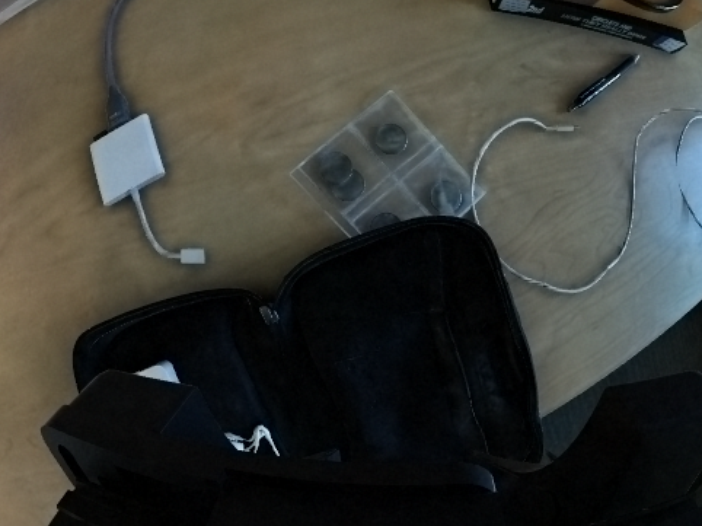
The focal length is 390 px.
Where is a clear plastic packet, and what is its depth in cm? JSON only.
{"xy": [408, 184], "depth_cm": 28.3}
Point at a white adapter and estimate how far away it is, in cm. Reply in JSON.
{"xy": [127, 162], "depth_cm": 24.0}
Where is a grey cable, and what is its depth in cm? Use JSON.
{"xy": [120, 114], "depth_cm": 24.2}
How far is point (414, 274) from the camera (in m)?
0.260
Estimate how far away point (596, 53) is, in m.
0.342
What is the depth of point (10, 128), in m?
0.227
